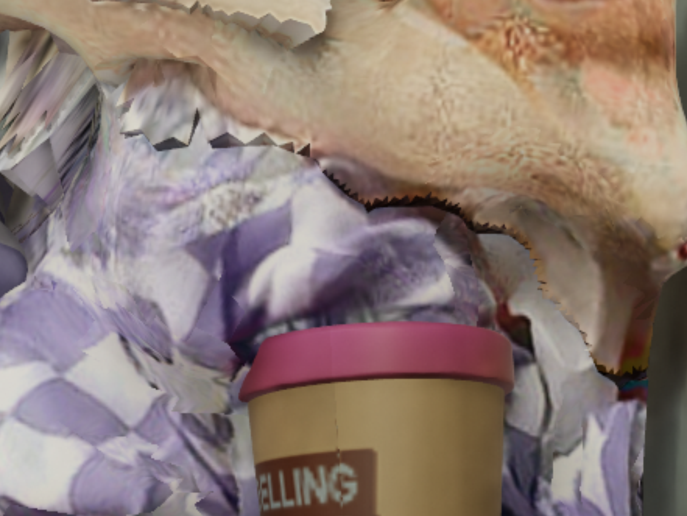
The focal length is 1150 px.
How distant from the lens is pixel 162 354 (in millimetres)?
199

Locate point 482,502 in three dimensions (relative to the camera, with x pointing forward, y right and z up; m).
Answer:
(0.195, 0.023, -0.041)

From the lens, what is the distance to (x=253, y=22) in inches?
7.35

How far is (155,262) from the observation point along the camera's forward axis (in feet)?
0.635

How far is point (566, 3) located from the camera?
0.198 meters

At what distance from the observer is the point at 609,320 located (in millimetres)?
208

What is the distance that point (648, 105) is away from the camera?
0.197m

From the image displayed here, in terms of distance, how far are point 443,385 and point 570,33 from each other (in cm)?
6.5

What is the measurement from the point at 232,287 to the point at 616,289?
6.8cm

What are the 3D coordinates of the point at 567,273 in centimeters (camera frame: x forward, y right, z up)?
(21.1, 4.1, -0.3)

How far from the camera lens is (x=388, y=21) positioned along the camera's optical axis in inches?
8.19

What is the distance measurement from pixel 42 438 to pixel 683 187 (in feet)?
0.389

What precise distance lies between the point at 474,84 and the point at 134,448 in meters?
0.089

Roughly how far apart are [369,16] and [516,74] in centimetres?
3.2

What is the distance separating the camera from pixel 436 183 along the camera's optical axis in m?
0.204

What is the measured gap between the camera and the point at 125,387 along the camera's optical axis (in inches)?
8.51

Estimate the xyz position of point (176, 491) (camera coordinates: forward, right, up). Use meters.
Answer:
(0.203, -0.029, -0.040)
